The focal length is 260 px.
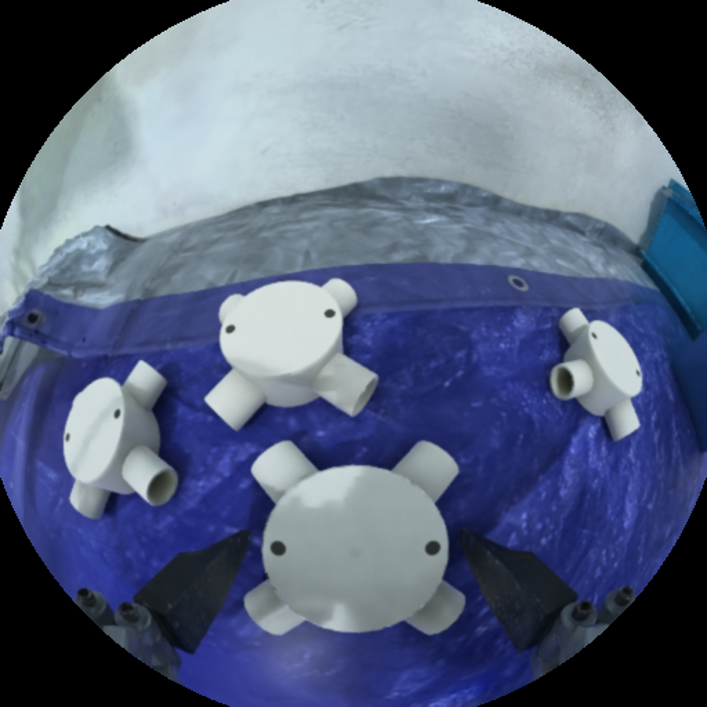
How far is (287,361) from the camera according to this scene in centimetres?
11.4

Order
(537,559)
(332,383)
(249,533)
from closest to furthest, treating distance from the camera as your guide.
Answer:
1. (537,559)
2. (249,533)
3. (332,383)

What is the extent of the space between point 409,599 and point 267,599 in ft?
0.18

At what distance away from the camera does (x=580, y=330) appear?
0.15 meters

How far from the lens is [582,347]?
132mm

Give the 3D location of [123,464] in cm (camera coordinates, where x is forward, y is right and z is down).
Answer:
(8.7, -12.0, 5.8)

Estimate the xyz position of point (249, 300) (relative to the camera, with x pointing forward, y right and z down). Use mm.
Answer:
(138, -60, -30)

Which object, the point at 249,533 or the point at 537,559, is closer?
the point at 537,559

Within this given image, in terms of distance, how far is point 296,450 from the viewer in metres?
0.11

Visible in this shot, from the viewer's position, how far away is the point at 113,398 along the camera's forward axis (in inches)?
3.86

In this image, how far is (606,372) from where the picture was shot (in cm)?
10.8

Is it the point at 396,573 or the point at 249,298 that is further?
the point at 249,298

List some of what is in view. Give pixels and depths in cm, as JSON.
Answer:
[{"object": "white fitting", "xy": [323, 566], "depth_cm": 6.6}]

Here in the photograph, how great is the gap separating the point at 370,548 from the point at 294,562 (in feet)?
0.09

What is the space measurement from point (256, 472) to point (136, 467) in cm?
6.8

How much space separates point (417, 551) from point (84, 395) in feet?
0.65

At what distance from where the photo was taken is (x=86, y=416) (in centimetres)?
9.0

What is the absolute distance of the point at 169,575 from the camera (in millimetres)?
39
